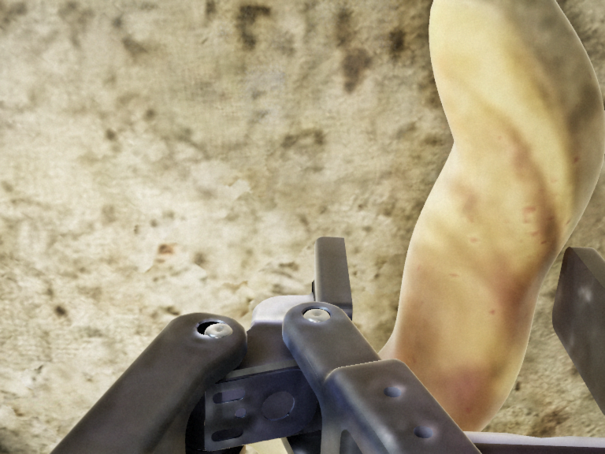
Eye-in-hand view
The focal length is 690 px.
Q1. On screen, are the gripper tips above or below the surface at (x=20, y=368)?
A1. Above.

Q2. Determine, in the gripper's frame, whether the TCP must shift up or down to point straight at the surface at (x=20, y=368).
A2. Down.

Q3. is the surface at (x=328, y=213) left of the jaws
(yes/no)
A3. Yes.

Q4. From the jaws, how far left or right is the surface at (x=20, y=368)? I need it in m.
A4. Left: 0.124 m.

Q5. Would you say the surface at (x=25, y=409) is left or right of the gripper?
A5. Left.

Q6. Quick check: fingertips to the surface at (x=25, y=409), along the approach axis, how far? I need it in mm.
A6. About 29 mm.

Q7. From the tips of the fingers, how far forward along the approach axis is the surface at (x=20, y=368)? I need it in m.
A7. About 0.025 m.

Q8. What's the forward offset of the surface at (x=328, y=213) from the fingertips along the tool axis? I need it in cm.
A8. About 2.1 cm.

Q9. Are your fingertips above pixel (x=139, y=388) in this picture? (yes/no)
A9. Yes.

